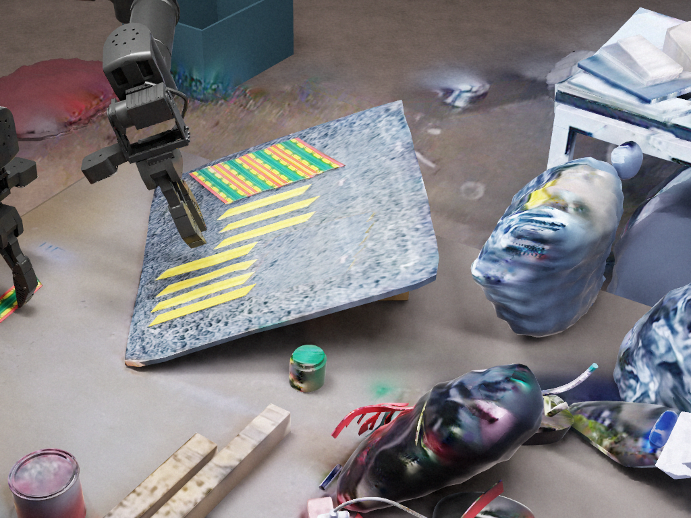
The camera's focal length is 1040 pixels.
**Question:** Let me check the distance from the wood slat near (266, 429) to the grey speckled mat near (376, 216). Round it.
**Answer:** 0.4 metres

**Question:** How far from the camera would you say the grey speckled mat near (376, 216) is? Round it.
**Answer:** 1.8 metres

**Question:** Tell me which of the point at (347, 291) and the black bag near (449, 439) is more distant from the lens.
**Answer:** the point at (347, 291)

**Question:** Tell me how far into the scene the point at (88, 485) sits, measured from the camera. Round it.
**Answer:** 1.5 metres

